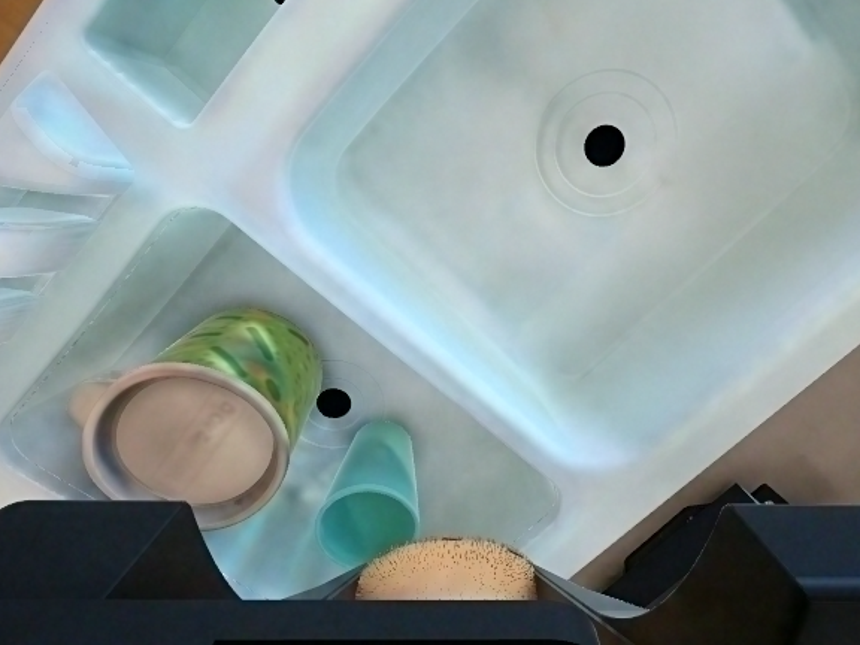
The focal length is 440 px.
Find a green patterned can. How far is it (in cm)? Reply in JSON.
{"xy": [247, 347], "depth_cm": 16.3}
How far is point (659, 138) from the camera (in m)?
0.194
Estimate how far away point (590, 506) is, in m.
0.175
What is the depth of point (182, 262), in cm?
17.0
